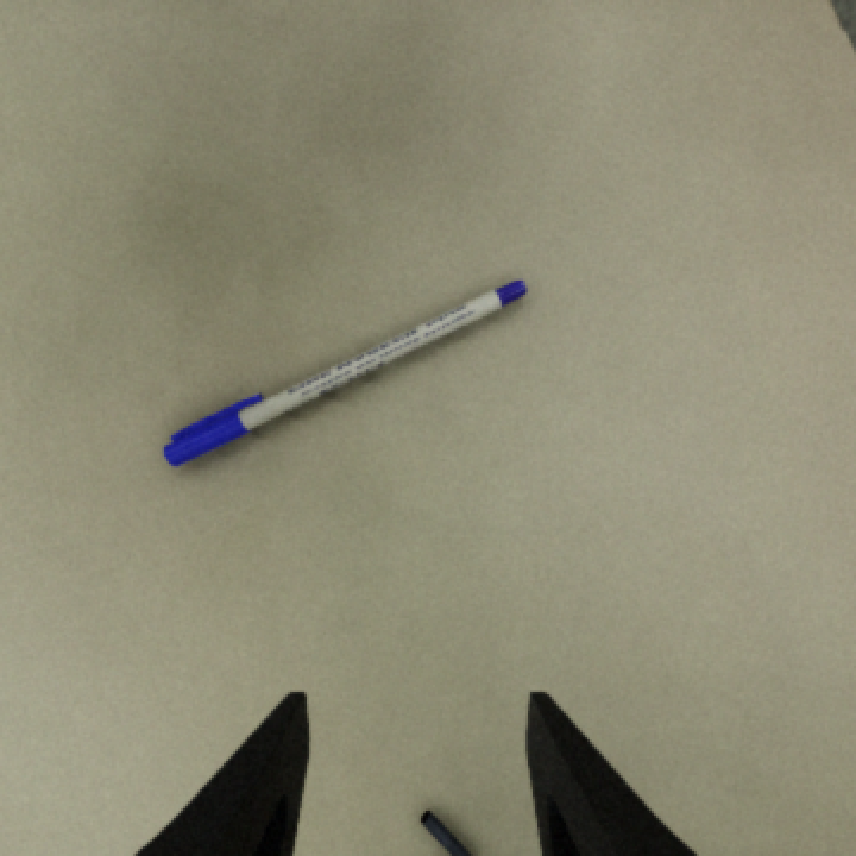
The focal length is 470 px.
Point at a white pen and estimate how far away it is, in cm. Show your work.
Position in the image: (476, 312)
Edge pixels: (242, 421), (498, 298)
Size in pixels = sqrt((498 - 242)^2 + (421 - 298)^2) = 284 px
Real size: about 11.7 cm
Depth = focal length * real size / size in pixels = 470 * 11.7 / 284 = 19.4 cm
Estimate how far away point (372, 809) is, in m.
0.20
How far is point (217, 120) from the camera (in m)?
0.21
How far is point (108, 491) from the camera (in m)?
0.20
